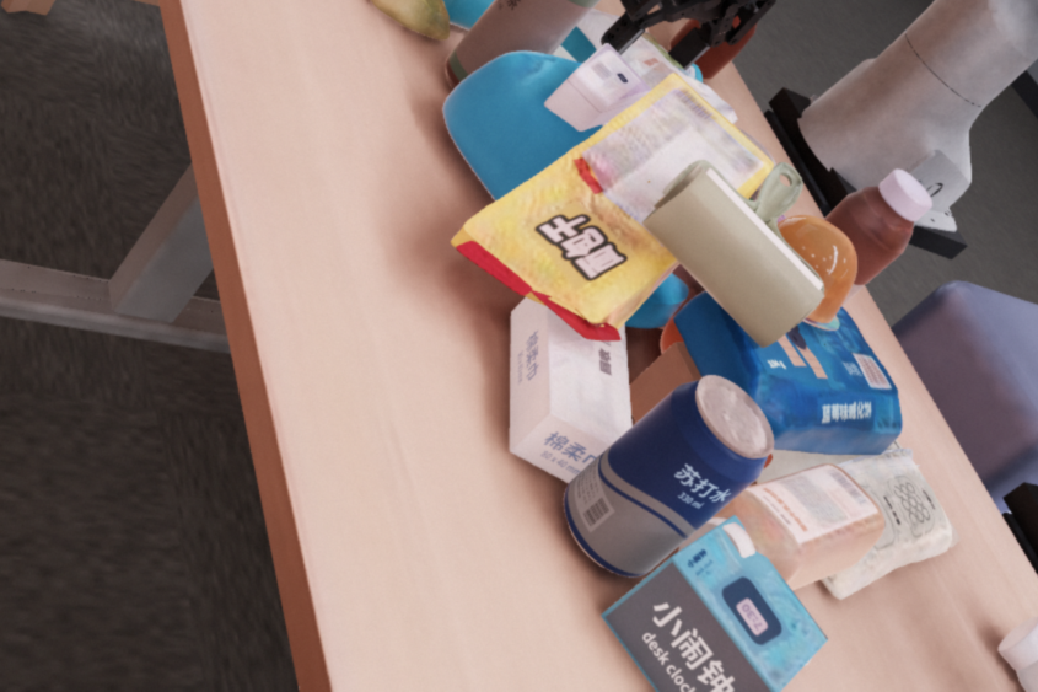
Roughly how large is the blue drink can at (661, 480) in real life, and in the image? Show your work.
Physical size: about 12.7 cm
Endpoints: (582, 550), (753, 400)
Apparent size = sqrt((753 - 582)^2 + (550 - 400)^2) = 227 px
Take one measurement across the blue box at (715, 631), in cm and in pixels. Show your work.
Physical size: about 9.6 cm
Endpoints: (648, 682), (784, 580)
Apparent size = sqrt((784 - 648)^2 + (682 - 580)^2) = 170 px
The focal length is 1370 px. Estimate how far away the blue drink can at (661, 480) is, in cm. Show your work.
Distance = focal length * physical size / apparent size = 1370 * 12.7 / 227 = 76.6 cm
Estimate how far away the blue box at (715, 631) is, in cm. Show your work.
Distance = focal length * physical size / apparent size = 1370 * 9.6 / 170 = 77.4 cm
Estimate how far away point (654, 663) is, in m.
0.732
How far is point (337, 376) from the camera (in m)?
0.753
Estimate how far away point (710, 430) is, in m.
0.723
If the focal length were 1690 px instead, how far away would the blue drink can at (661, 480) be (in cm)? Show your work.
Distance = focal length * physical size / apparent size = 1690 * 12.7 / 227 = 94.6 cm
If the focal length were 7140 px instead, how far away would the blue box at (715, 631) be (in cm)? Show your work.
Distance = focal length * physical size / apparent size = 7140 * 9.6 / 170 = 403.2 cm
